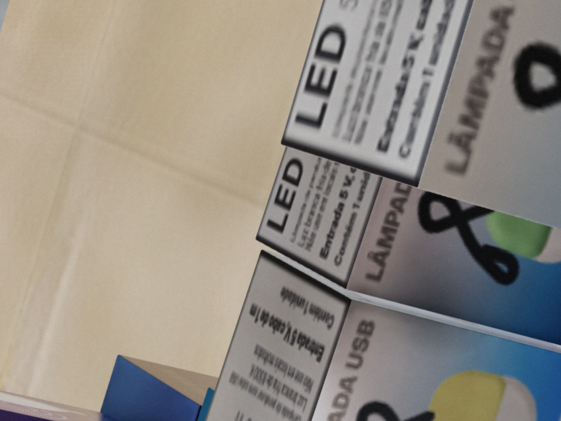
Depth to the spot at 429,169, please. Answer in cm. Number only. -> 47.3
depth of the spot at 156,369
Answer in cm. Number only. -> 89.3
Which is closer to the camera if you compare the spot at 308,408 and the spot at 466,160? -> spot at 466,160
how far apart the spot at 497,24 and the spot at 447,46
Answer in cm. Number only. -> 1.1
